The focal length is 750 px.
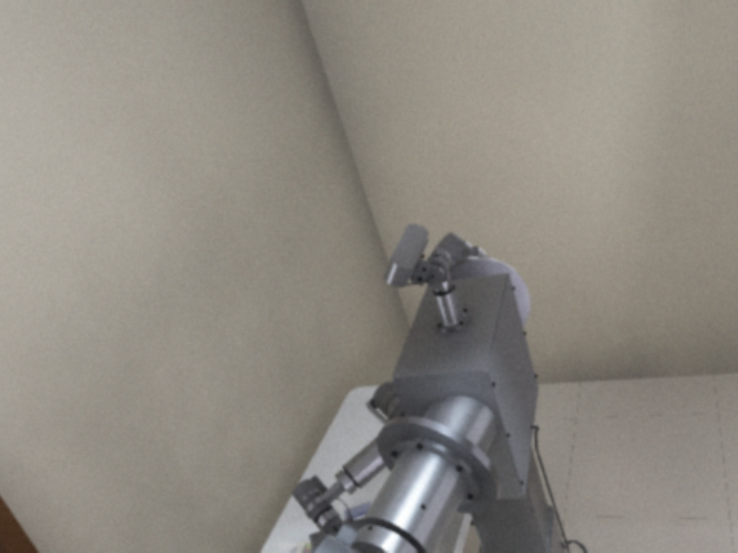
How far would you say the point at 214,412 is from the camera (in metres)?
2.28

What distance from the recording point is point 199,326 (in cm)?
226.4

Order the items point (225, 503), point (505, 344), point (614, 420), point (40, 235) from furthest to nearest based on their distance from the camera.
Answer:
point (614, 420)
point (225, 503)
point (40, 235)
point (505, 344)

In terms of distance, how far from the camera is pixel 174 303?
2172 millimetres

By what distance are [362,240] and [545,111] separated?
96.6 centimetres

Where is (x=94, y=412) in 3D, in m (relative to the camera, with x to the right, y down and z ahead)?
(-0.676, 0.335, 1.847)

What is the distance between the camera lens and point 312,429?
281.6cm

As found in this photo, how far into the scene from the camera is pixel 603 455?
3.21m

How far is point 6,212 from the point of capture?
167.9 centimetres

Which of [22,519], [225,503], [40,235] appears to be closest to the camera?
[22,519]

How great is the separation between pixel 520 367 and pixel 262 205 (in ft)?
4.71

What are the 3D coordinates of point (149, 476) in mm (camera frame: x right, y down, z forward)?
(-583, 534, 1998)

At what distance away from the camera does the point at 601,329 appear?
11.500ft

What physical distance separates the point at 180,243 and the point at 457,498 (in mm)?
1330

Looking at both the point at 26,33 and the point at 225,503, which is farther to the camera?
the point at 225,503

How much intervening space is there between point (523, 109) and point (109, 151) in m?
1.75

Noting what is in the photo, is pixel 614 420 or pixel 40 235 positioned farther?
pixel 614 420

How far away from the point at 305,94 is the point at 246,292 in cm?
98.4

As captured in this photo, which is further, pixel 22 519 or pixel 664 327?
pixel 664 327

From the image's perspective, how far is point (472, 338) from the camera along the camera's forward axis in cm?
133.3

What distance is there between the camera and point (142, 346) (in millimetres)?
2029

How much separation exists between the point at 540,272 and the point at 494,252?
0.744 ft

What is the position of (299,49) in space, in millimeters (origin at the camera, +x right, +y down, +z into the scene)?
(-285, -925, 3072)
